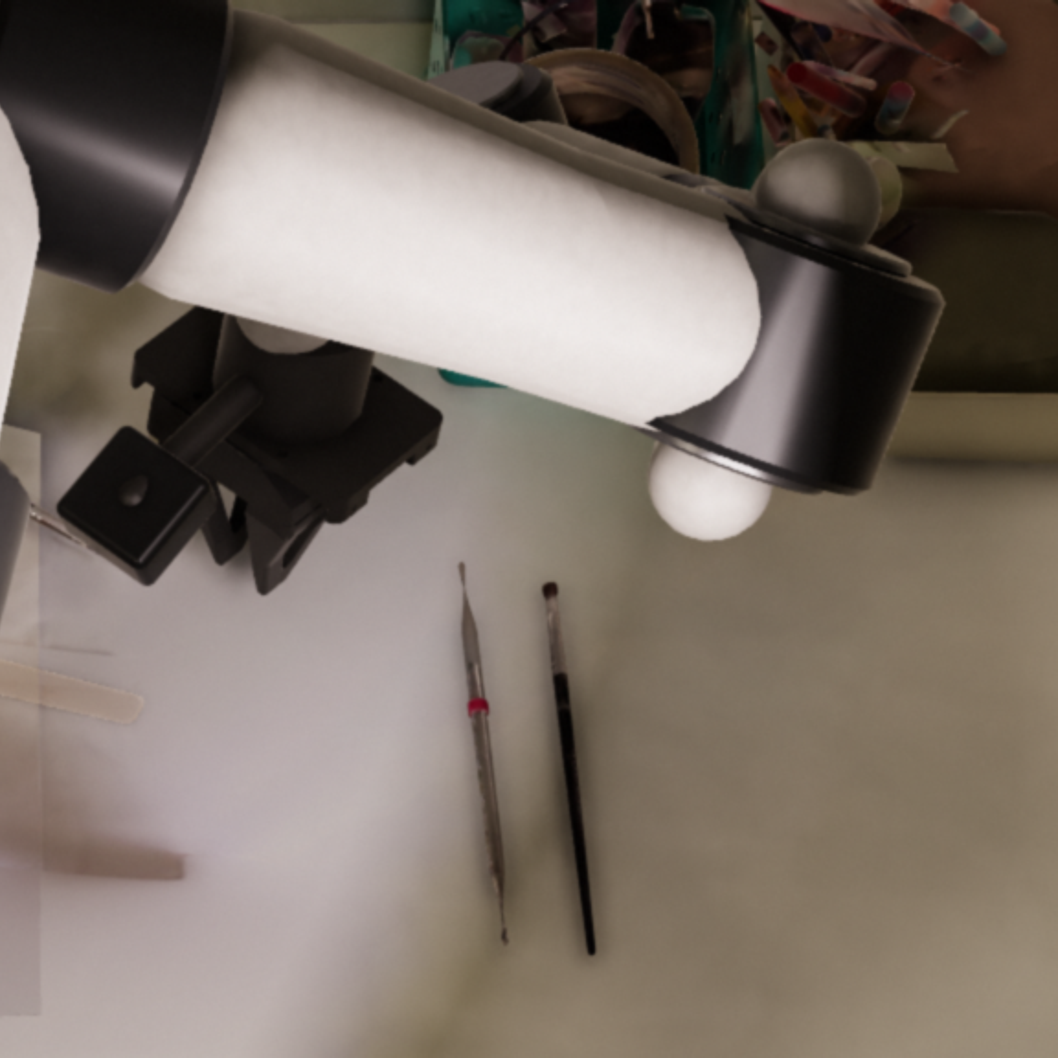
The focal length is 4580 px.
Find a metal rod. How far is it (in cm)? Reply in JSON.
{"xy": [485, 763], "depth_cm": 176.4}
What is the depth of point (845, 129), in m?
1.87
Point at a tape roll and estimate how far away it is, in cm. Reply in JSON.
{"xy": [607, 76], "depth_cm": 187.3}
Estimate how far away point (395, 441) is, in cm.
168.1
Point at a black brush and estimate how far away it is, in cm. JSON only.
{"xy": [586, 902], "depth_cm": 173.2}
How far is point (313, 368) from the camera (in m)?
1.64
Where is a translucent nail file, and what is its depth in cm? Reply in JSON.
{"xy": [41, 682], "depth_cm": 177.8}
